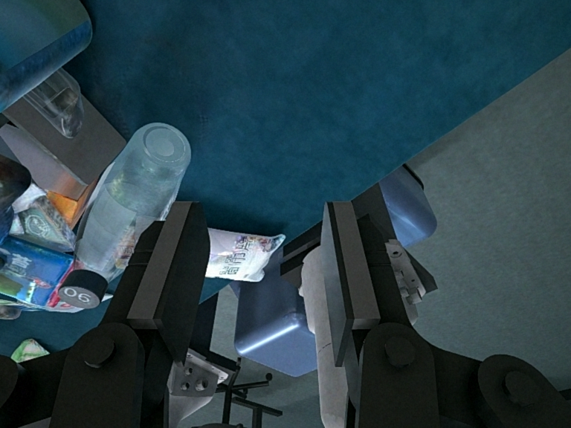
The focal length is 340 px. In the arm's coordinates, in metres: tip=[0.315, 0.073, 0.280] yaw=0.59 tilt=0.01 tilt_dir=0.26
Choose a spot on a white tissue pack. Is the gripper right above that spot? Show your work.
White tissue pack: at (229, 247)
Where the gripper would land: (276, 3)
Error right in the image ≈ -0.068 m
Error up in the image ≈ -0.276 m
Image right, in the arm's axes = (cos(yaw), sin(yaw)) = (cos(0.59), sin(0.59)) = (0.831, 0.556)
Image up, in the arm's axes = (-sin(yaw), cos(yaw)) = (-0.556, 0.831)
Move = error right × image right + error up × image up = -0.068 × (0.831, 0.556) + (-0.276) × (-0.556, 0.831) = (0.097, -0.267) m
Target = tip + move = (0.315, 0.073) + (0.097, -0.267) = (0.412, -0.194) m
Length of the move = √(0.097² + (-0.267)²) = 0.284 m
Lined up (within 0.02 m)? 0.284 ≥ 0.02, so no
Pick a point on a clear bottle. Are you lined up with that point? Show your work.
Clear bottle: at (135, 193)
Where the gripper would land: (276, 3)
Error right in the image ≈ -0.121 m
Error up in the image ≈ -0.116 m
Image right, in the arm's axes = (cos(yaw), sin(yaw)) = (cos(0.59), sin(0.59)) = (0.831, 0.556)
Image up, in the arm's axes = (-sin(yaw), cos(yaw)) = (-0.556, 0.831)
Move = error right × image right + error up × image up = -0.121 × (0.831, 0.556) + (-0.116) × (-0.556, 0.831) = (-0.036, -0.164) m
Target = tip + move = (0.315, 0.073) + (-0.036, -0.164) = (0.279, -0.091) m
Length of the move = √((-0.036)² + (-0.164)²) = 0.168 m
Lined up (within 0.02 m)? 0.168 ≥ 0.02, so no
